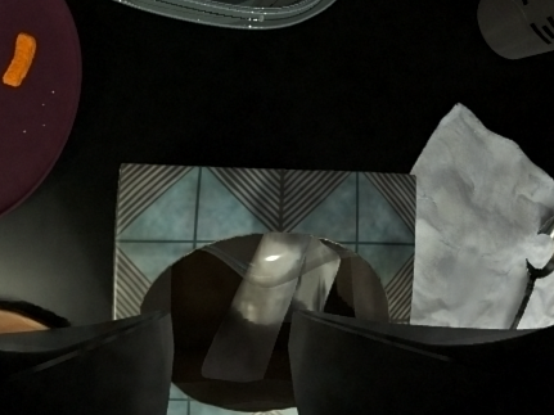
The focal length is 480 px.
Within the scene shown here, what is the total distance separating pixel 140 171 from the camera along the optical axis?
15.5cm

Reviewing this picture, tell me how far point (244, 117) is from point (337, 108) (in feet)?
0.202

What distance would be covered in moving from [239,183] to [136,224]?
3.7 cm

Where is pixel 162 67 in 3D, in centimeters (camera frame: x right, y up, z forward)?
(-7.0, 8.6, 28.1)

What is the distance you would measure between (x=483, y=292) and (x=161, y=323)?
31.1 cm

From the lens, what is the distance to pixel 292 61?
300 mm

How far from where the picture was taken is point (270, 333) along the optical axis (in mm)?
221

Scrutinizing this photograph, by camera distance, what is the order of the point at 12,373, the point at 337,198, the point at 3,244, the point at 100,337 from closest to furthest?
the point at 12,373, the point at 100,337, the point at 337,198, the point at 3,244

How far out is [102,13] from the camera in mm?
271

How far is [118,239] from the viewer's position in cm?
15.5

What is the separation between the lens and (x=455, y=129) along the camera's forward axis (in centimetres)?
32.5

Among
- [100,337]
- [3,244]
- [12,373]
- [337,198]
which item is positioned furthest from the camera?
[3,244]

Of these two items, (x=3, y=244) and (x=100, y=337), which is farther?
(x=3, y=244)

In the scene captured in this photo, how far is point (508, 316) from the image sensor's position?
34.3 cm

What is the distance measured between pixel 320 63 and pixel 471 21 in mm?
133

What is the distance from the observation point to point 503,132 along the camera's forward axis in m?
0.340

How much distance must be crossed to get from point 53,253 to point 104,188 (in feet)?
0.172

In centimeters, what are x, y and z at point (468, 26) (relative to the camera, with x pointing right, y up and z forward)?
(14.9, 13.3, 33.1)

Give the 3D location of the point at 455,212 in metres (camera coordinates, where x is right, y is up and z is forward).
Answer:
(0.125, -0.005, 0.323)

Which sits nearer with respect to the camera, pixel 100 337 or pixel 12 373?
pixel 12 373

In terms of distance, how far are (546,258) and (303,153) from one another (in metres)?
0.215

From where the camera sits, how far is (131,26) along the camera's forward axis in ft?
0.904
